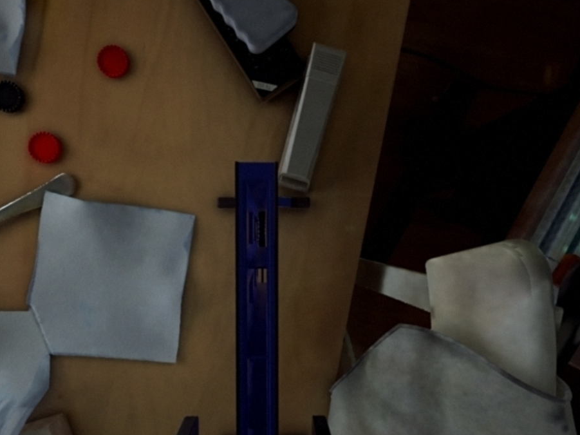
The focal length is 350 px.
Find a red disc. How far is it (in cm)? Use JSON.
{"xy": [116, 64], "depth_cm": 36.8}
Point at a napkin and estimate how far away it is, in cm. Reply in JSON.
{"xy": [83, 310], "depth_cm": 37.5}
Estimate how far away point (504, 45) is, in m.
1.12
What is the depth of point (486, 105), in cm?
112.5
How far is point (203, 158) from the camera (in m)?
0.38
